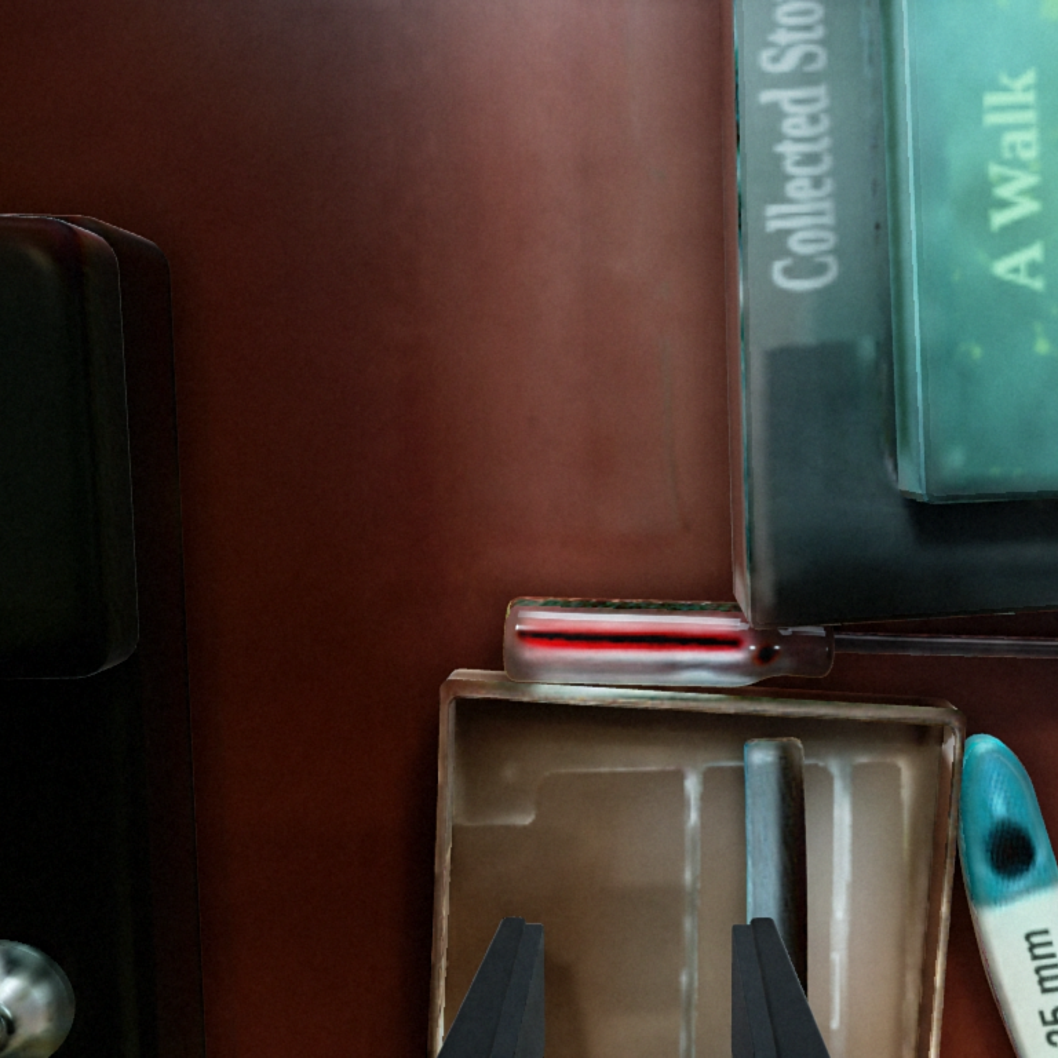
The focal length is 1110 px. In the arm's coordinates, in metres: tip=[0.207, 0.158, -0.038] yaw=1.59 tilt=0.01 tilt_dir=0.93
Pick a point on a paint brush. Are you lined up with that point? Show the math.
Paint brush: at (1018, 891)
Where the gripper would land: (638, 942)
Gap right in the picture ≈ 0.068 m
Gap up in the picture ≈ 0.011 m
Picture right, in the arm's axes = (cos(yaw), sin(yaw)) = (cos(1.59), sin(1.59)) = (-0.019, 1.000)
Picture up, in the arm's axes = (-sin(yaw), cos(yaw)) = (-1.000, -0.019)
Move = gap right × picture right + gap up × picture up = 0.068 × (-0.019, 1.000) + 0.011 × (-1.000, -0.019) = (-0.012, 0.068) m
New position = tip + move = (0.207, 0.158) + (-0.012, 0.068) = (0.195, 0.226) m
Distance to move = √((-0.012)² + 0.068²) = 0.069 m
Lined up (within 0.02 m)? 0.069 ≥ 0.02, so no
